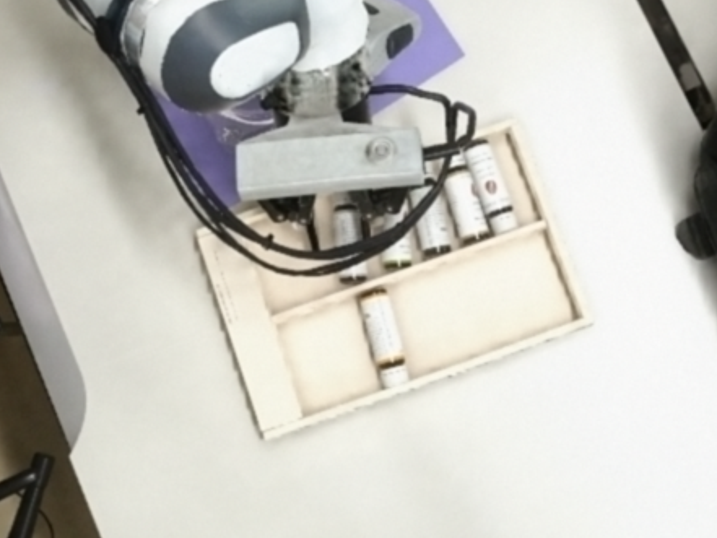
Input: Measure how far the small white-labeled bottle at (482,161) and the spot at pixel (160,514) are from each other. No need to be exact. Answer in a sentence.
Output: Measured in 3D, the distance from the small white-labeled bottle at (482,161) to the spot at pixel (160,514) is 0.4 metres.
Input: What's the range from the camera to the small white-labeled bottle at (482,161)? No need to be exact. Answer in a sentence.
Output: Along the camera's viewing axis, the small white-labeled bottle at (482,161) is 1.2 metres out.
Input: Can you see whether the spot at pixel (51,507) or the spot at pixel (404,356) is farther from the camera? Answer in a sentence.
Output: Of the spot at pixel (51,507) and the spot at pixel (404,356), the more remote from the camera is the spot at pixel (51,507).
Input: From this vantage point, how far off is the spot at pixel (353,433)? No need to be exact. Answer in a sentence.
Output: The distance between the lens and the spot at pixel (353,433) is 1.2 metres.
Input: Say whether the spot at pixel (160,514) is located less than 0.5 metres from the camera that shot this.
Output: no
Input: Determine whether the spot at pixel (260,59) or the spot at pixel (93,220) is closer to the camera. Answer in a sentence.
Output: From the camera's viewpoint, the closer of the spot at pixel (260,59) and the spot at pixel (93,220) is the spot at pixel (260,59).
